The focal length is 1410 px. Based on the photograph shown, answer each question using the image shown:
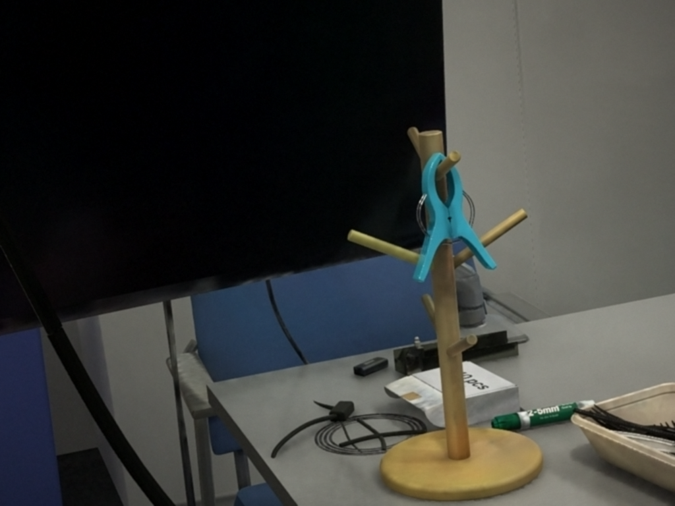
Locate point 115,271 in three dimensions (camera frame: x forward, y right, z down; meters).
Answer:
(1.545, -0.243, 0.021)

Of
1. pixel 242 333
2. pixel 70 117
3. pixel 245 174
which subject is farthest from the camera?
pixel 242 333

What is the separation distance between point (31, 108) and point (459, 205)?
0.463 m

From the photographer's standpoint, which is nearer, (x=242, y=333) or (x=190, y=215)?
(x=190, y=215)

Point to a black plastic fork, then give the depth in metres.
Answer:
(668,435), 1.378 metres

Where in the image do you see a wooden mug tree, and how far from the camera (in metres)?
(450,451), 1.431 metres

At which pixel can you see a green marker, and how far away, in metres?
(561,411), 1.534 metres

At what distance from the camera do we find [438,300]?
4.569 feet

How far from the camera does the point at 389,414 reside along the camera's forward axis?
5.323 feet

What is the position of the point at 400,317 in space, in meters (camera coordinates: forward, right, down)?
(2.300, 0.103, 0.105)

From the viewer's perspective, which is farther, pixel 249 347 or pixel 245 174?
pixel 249 347

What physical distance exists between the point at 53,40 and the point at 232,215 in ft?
0.929

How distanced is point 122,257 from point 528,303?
916mm

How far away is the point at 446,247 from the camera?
1379 millimetres

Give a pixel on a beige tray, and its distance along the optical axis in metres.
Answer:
(639, 456), 1.335 metres

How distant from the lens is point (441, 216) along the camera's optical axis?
133.7 centimetres

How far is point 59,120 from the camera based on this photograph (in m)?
1.480

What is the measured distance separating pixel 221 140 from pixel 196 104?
51 mm

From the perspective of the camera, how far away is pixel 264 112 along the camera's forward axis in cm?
158.4

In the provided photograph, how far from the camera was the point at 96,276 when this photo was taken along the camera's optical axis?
60.49 inches

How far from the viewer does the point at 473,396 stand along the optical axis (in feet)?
5.109

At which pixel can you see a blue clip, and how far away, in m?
(450, 226), 1.339 m
